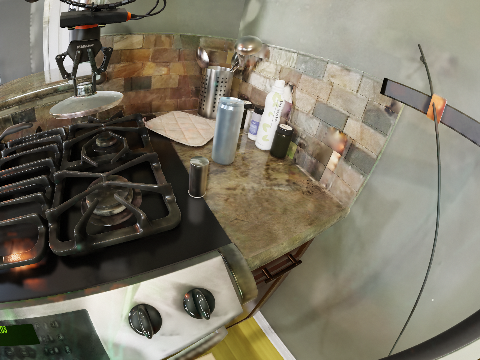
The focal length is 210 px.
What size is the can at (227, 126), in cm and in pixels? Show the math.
Real size ≈ 15.9 cm
Opposite edges: (221, 164), (232, 97)
Size in pixels = √((232 - 221)² + (164 - 97)²) = 68 px
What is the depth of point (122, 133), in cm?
53.6
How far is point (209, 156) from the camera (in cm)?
52.2
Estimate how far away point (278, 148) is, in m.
0.562
